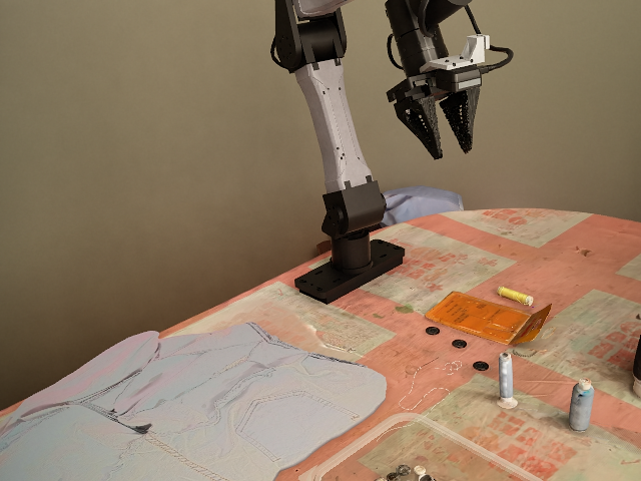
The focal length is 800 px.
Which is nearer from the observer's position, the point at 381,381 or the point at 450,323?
the point at 381,381

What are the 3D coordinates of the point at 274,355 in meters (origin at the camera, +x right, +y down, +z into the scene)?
(-0.063, 0.158, 1.111)

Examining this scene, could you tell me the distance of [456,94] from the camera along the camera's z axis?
3.300 ft

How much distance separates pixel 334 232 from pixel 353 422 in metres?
0.358

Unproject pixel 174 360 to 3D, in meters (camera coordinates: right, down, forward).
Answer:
(-0.202, 0.166, 1.117)

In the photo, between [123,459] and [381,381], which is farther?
[381,381]

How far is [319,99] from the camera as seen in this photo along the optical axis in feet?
3.961

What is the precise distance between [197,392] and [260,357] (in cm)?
10.7

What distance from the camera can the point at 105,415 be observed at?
1013 millimetres

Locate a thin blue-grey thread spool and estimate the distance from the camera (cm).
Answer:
[505, 362], 96.5 cm

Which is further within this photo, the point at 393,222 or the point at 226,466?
the point at 393,222

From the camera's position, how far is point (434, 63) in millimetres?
930

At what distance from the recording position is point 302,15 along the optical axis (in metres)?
1.173

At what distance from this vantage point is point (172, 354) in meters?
1.130

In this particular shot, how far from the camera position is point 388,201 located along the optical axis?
1912 millimetres

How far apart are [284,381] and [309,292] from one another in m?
0.221

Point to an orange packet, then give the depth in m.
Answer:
(503,323), 1.150 m

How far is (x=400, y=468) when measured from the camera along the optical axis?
89.5cm

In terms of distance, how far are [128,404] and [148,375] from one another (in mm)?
64

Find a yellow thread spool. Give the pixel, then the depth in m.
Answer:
(506, 295), 1.219 m
